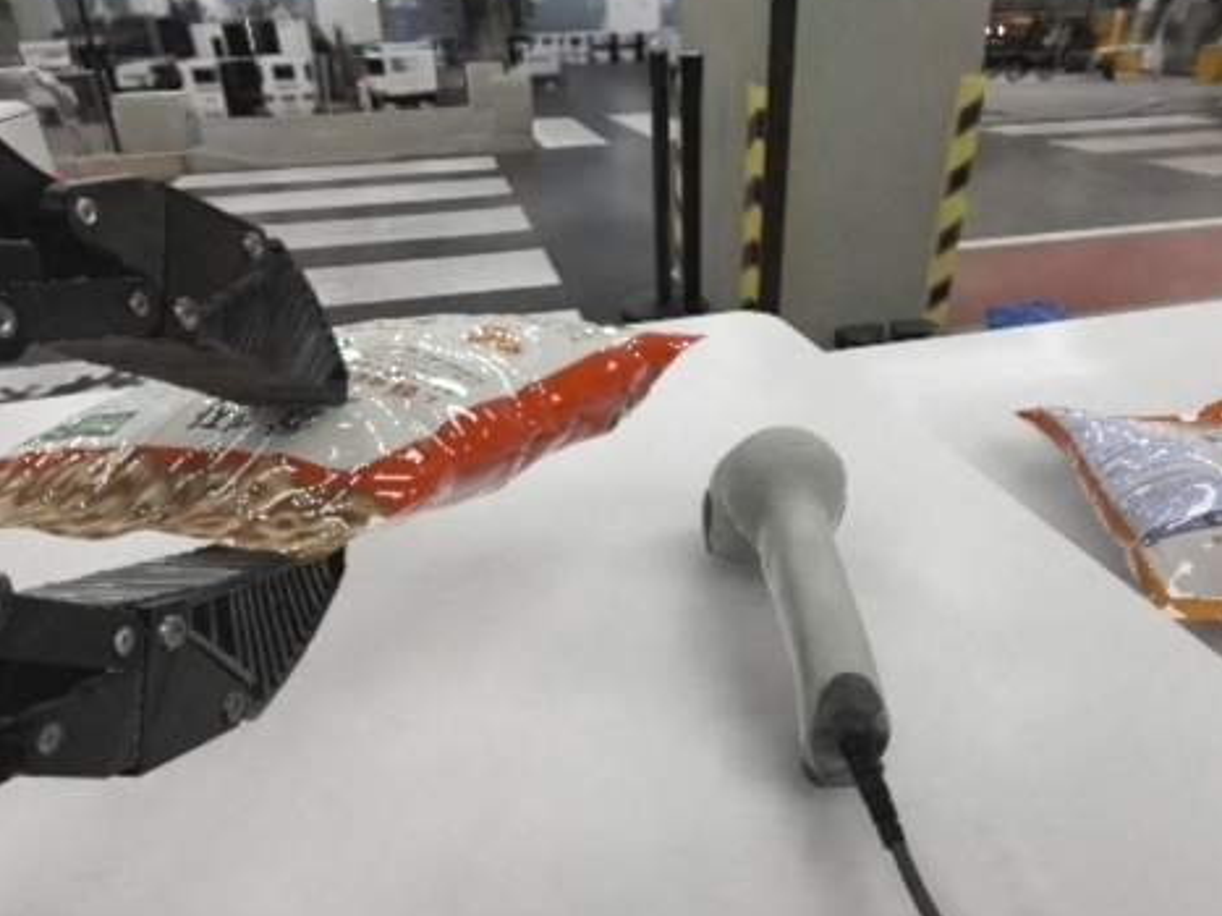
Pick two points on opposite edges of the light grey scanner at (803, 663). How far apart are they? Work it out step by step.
Real span ≈ 14.3 cm
Endpoints: (761, 429), (826, 790)
Apparent span = √((826 - 761)² + (790 - 429)²) = 367 px
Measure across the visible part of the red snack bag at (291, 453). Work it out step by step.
Real span ≈ 20.4 cm
Endpoints: (34, 528), (701, 335)
Apparent span = √((701 - 34)² + (528 - 335)²) = 694 px
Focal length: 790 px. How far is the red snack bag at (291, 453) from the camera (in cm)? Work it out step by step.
Depth = focal length × real span / apparent span = 790 × 20.4 / 694 = 23.2 cm
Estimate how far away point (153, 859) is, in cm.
27.3
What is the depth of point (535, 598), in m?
0.390
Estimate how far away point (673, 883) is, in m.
0.261
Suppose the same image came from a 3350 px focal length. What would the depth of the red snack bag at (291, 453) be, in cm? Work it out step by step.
Depth = focal length × real span / apparent span = 3350 × 20.4 / 694 = 98.5 cm
